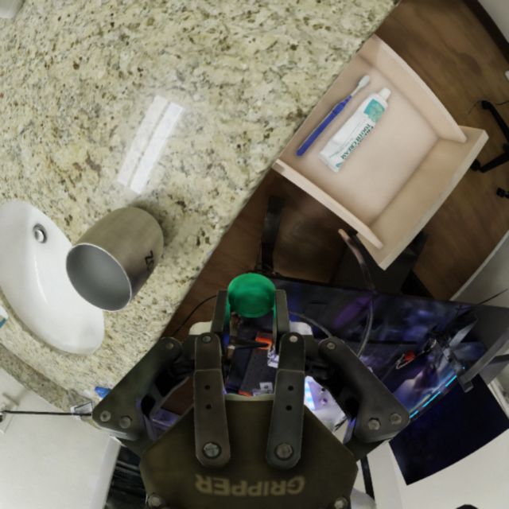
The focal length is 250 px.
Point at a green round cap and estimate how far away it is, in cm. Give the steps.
Location: (244, 289)
Opposite edges: (228, 295), (274, 295)
Apparent span = 274 - 228 = 46 px
True span ≈ 2.9 cm
Distance from the camera = focal length · true span / apparent span = 250 · 2.9 / 46 = 15.8 cm
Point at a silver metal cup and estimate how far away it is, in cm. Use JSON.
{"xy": [110, 246], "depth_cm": 19.4}
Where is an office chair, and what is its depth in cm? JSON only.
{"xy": [499, 119], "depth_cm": 72.4}
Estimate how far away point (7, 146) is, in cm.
22.8
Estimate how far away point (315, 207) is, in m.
1.137
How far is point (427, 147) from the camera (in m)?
0.358
